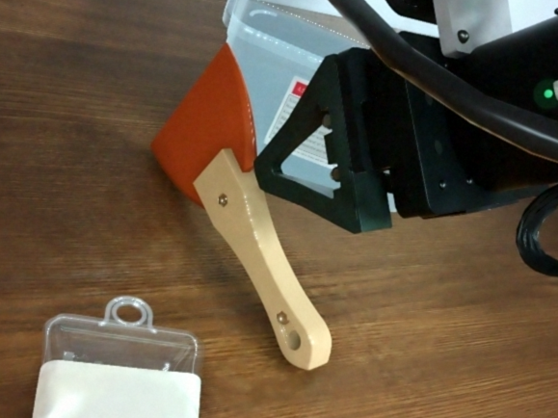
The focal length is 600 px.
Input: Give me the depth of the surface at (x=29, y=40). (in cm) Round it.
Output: 44 cm
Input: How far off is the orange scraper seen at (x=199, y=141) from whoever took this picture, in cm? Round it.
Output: 36 cm
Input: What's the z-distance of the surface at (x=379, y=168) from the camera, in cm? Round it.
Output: 21 cm
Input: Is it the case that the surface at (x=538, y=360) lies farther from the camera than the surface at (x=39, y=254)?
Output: yes
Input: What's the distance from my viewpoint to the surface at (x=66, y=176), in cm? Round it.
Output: 36 cm
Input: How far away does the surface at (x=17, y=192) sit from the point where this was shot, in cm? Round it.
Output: 33 cm
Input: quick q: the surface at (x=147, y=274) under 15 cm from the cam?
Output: no
